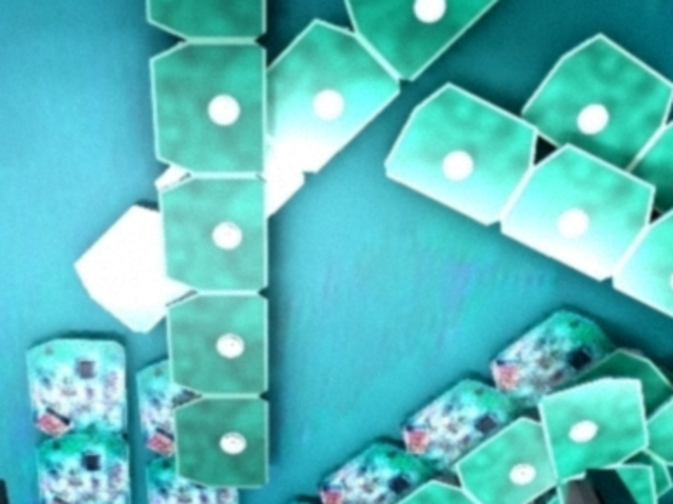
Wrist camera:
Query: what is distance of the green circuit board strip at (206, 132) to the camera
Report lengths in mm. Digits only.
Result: 167
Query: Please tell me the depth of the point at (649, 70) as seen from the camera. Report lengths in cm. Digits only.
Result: 17.2
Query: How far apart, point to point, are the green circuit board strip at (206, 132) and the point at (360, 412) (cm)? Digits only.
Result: 8.6
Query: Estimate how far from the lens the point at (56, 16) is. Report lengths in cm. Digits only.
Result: 16.1
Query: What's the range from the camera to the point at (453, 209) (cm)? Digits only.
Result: 18.5
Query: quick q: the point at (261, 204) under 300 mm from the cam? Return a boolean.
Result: true
